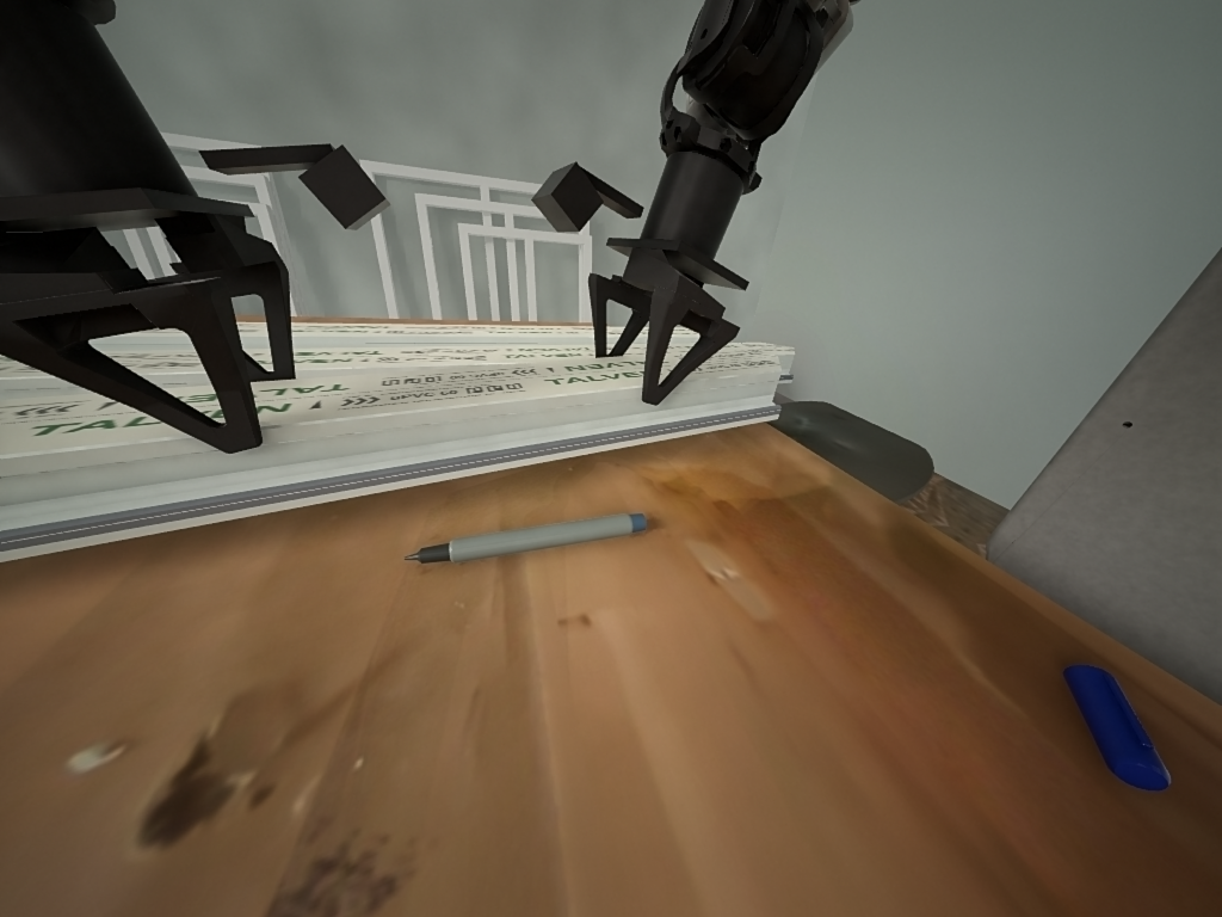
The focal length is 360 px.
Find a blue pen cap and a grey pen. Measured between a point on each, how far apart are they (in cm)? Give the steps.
Blue pen cap: at (1109, 702), depth: about 14.0 cm
Grey pen: at (511, 542), depth: about 19.3 cm
Gap in the image plane: about 25.4 cm
Depth gap = 19.3 - 14.0 = 5.3 cm
Distance = sqrt(gap in the image plane^2 + depth gap^2) = sqrt(25.4^2 + 5.3^2) = 25.9 cm
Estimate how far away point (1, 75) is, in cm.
11.4
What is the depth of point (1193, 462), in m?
0.206
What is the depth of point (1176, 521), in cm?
21.1
